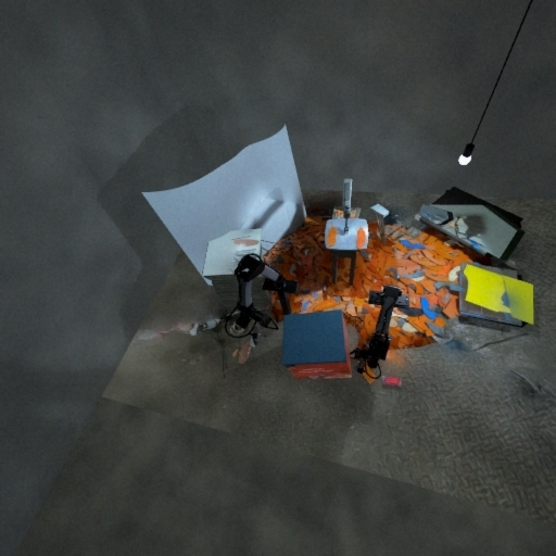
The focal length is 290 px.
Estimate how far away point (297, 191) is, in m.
2.274
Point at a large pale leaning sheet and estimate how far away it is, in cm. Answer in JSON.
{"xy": [262, 197], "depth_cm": 205.0}
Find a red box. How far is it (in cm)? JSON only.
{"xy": [315, 344], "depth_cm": 156.2}
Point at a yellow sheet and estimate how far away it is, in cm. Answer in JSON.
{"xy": [510, 295], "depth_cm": 181.5}
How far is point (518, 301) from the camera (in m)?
1.788
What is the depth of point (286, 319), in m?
1.701
